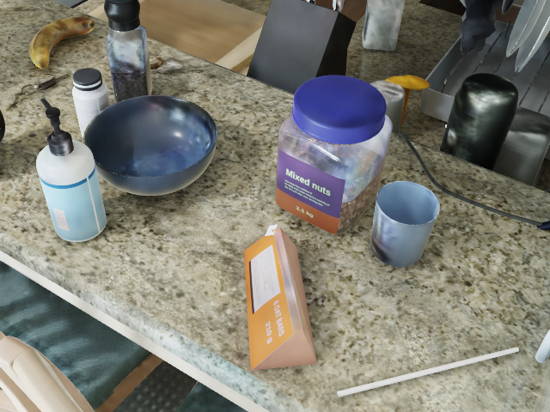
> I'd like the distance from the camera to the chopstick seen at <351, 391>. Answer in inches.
26.6
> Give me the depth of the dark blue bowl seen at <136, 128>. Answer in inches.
37.3
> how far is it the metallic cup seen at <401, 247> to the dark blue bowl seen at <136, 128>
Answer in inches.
17.2
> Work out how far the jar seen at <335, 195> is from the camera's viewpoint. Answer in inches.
30.9
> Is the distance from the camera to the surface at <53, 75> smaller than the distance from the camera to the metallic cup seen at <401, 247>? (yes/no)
No
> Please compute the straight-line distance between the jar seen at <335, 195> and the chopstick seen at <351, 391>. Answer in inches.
9.4
